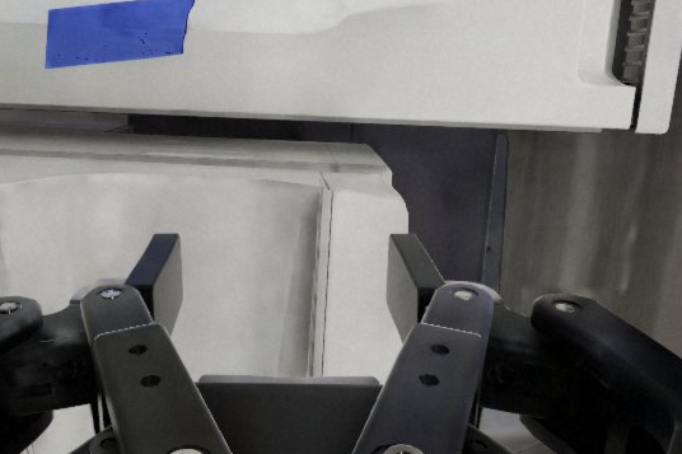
Query: left/right + up/down from the tool axis to the point at (24,275)
Answer in mm. Just the number. Count right and up as positive.
Result: (-92, -19)
Query: What distance is the point at (24,275) from the camera at (mm)? Just the number.
Result: 206
